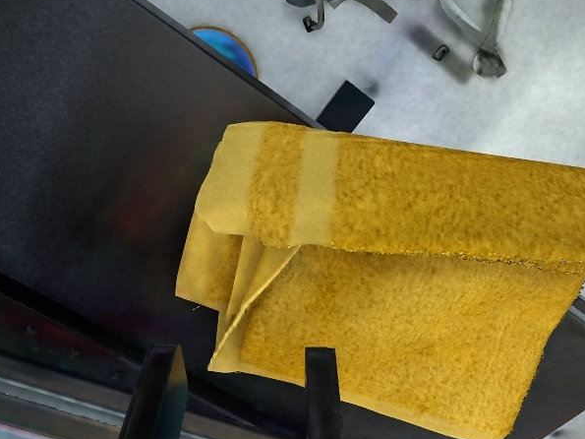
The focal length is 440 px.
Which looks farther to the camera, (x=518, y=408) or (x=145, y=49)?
(x=518, y=408)

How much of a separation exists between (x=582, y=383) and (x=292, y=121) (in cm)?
21.4

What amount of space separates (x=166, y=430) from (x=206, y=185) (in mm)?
87

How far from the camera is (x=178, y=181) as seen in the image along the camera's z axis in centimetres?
20.6

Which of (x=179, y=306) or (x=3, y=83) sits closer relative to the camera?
(x=3, y=83)

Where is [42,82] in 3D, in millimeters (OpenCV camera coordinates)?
(-108, -59, 190)

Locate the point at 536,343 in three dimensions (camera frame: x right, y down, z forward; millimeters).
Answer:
(115, 58, 210)

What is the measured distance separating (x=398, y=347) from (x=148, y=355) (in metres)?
0.14

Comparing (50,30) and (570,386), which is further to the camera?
(570,386)

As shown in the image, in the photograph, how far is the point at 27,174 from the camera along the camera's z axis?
0.21 meters

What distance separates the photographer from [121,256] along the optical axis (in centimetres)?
22.5

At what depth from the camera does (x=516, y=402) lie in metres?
0.22

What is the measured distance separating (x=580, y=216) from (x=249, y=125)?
128 mm

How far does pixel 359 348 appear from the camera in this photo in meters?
0.20

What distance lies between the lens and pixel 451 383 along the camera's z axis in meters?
0.22

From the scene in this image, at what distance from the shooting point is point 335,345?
20.3 centimetres

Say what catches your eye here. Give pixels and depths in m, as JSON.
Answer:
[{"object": "yellow towel", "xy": [359, 222], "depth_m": 0.156}]

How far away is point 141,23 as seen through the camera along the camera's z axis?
177 mm
